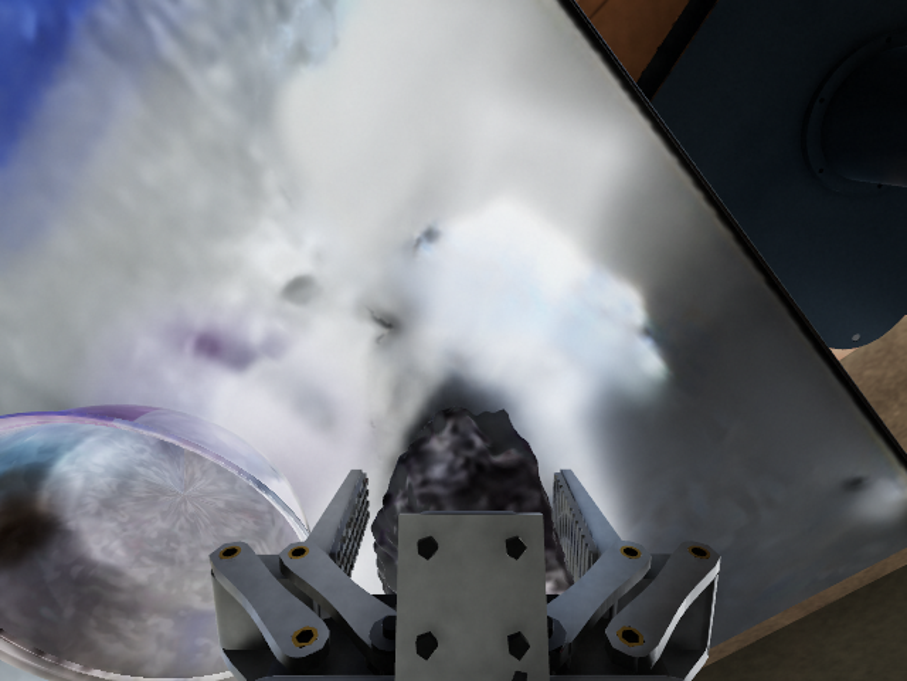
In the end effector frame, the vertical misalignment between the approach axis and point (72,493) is 2 cm down.
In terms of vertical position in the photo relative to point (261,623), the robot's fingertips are further up.
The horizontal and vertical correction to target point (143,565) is 18 cm left and 7 cm down.
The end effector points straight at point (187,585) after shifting 16 cm left and 9 cm down.
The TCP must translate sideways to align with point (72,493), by 20 cm left.
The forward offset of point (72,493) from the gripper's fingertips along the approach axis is 3 cm.
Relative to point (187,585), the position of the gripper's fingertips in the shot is higher.
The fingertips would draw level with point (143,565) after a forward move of 4 cm.
